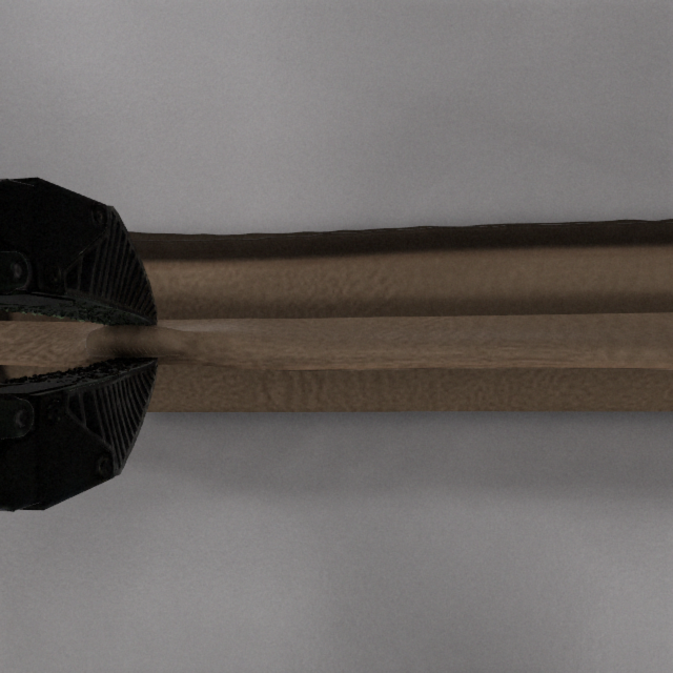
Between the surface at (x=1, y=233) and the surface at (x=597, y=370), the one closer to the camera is the surface at (x=1, y=233).
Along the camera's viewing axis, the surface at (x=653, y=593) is 0.247 meters out.
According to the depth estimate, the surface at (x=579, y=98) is 0.266 meters from the camera.
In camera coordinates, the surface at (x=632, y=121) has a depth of 0.262 meters.
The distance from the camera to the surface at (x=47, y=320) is 0.285 meters.
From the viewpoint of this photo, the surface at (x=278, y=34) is 0.286 meters away.
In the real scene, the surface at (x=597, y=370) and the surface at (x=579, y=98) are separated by 0.121 meters, point to point.
